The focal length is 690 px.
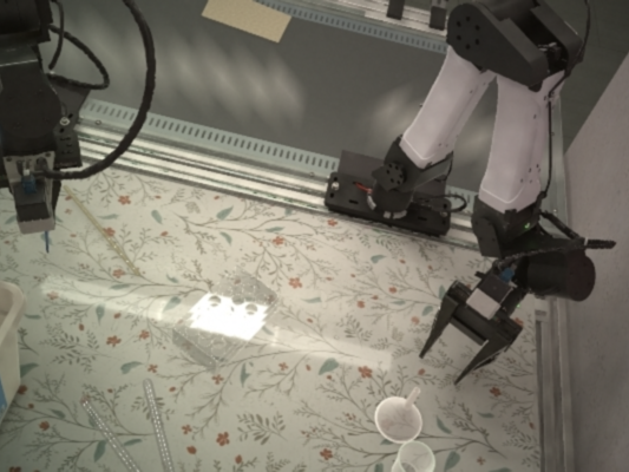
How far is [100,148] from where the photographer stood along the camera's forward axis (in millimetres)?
1086

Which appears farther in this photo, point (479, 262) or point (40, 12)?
point (479, 262)

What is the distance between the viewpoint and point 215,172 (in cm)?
109.3

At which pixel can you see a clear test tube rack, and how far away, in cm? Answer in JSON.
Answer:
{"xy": [220, 309], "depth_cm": 89.3}

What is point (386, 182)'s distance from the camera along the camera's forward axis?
3.290 ft

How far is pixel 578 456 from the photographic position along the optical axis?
3.080 feet

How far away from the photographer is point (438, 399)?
0.913 m

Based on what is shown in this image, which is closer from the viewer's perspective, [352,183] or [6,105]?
[6,105]

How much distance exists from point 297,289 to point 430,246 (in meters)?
0.228

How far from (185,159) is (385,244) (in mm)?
347

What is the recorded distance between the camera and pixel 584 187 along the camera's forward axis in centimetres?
115.6

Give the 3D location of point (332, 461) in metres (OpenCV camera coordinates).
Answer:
(0.022, 0.275, 0.841)

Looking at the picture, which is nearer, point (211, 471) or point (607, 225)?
point (211, 471)

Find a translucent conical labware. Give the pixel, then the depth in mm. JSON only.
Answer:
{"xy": [392, 419], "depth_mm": 861}

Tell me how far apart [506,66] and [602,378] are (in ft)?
1.490

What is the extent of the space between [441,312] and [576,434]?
0.963 ft

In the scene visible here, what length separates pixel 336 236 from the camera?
105.2cm

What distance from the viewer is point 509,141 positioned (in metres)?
0.804

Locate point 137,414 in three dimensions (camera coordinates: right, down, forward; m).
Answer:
(-0.215, 0.217, 0.840)
